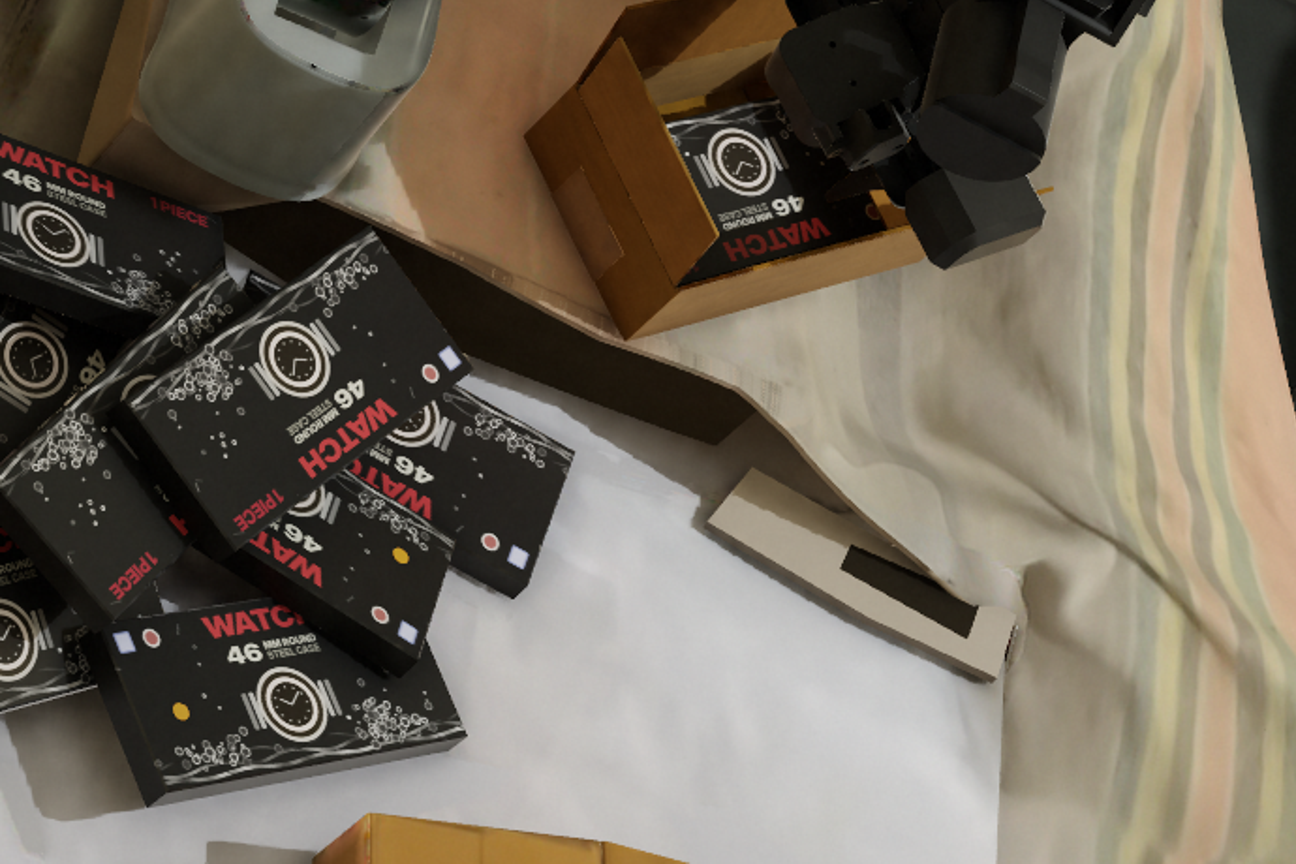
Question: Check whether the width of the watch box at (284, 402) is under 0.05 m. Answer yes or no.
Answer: no

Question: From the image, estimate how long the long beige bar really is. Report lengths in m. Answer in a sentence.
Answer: The physical length of the long beige bar comes to roughly 0.16 m.

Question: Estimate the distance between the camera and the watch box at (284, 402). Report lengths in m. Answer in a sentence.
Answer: The range from the camera to the watch box at (284, 402) is 2.27 m.

